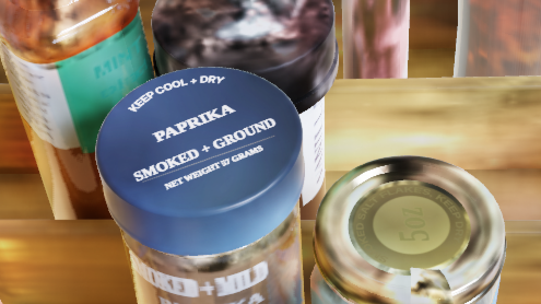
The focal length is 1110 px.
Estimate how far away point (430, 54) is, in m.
0.435
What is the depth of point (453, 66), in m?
0.429
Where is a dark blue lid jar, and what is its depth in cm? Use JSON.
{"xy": [189, 166], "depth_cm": 26.0}
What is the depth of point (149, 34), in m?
0.441
